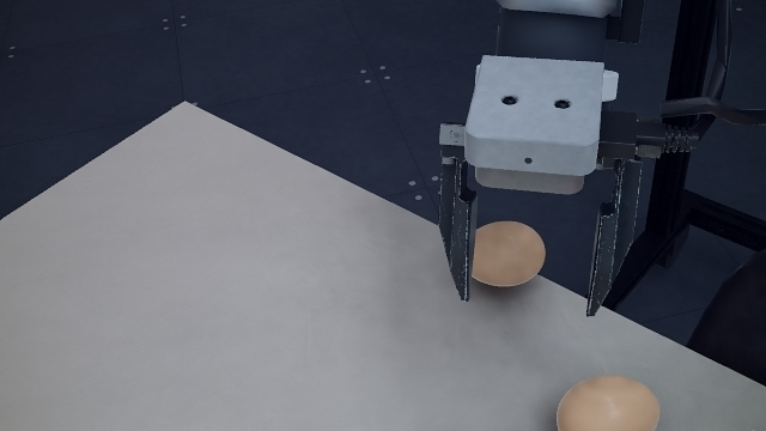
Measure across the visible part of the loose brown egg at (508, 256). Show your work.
Physical span ~ 3.8 cm
Opposite edges: (508, 221), (508, 286)
Span in pixels = 286 - 221 = 65 px
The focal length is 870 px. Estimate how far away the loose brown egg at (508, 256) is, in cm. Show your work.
Distance = focal length * physical span / span in pixels = 870 * 3.8 / 65 = 50.9 cm
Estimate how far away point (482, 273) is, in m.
0.515
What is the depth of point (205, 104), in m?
2.217
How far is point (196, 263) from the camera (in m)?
0.570
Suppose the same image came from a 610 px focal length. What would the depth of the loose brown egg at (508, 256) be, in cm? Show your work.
Distance = focal length * physical span / span in pixels = 610 * 3.8 / 65 = 35.7 cm
